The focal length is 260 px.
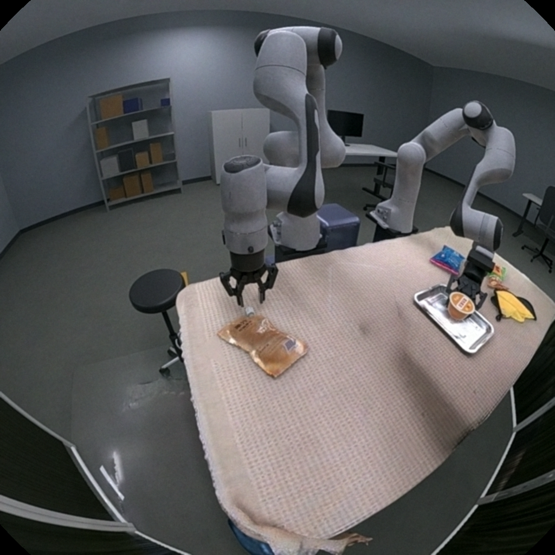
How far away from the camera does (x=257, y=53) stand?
46.0 centimetres

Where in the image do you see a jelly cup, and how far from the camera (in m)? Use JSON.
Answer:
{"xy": [457, 307], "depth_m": 0.577}

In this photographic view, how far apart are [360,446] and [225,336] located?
0.376m

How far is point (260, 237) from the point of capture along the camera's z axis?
19.18 inches

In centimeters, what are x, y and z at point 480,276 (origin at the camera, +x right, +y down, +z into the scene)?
(60.6, -0.4, 59.7)

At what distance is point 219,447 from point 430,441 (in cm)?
40.2

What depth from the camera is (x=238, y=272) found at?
0.557 m

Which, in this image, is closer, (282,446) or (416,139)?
(282,446)

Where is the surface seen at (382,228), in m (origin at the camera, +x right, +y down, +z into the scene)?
(0.475, -0.219, 1.078)

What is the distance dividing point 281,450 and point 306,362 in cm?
20.3

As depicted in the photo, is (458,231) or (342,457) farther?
(458,231)

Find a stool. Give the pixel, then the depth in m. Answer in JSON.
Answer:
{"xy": [159, 289], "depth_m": 0.988}

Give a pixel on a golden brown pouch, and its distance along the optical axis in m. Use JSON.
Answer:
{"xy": [286, 349], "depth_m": 0.534}

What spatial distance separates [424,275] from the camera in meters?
0.788

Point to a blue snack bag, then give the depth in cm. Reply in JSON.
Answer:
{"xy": [452, 256], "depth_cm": 83.1}

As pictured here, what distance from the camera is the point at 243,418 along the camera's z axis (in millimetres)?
428

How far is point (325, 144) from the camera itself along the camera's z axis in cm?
65.4

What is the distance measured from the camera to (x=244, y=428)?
0.412 metres

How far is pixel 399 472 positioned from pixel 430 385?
0.215 metres

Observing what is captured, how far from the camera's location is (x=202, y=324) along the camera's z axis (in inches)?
24.19

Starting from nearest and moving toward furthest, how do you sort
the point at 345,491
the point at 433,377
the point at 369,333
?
the point at 345,491, the point at 433,377, the point at 369,333
